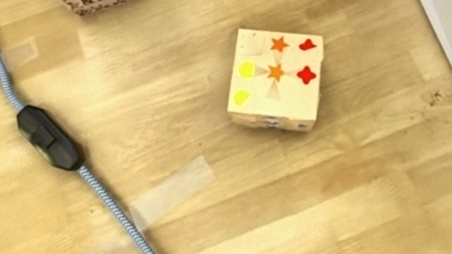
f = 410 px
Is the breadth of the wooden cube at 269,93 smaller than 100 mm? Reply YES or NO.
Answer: YES
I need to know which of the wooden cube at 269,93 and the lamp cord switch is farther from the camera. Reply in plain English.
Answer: The lamp cord switch is the more distant one.
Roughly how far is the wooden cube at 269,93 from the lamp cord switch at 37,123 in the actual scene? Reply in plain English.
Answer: About 174 mm apart.
